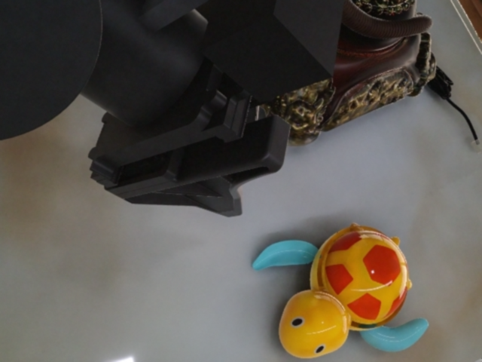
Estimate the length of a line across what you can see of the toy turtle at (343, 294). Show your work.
Actual size: about 8.9 cm
Edges: (281, 316), (408, 272)
Apparent size = sqrt((408 - 281)^2 + (316 - 272)^2) = 134 px
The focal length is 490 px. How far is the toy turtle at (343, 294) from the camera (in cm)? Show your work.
Distance = focal length * actual size / apparent size = 490 * 8.9 / 134 = 32.5 cm
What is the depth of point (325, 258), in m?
0.335
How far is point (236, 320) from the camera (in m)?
0.326
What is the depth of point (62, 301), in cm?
29.4
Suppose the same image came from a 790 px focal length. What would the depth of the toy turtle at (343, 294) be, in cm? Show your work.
Distance = focal length * actual size / apparent size = 790 * 8.9 / 134 = 52.5 cm
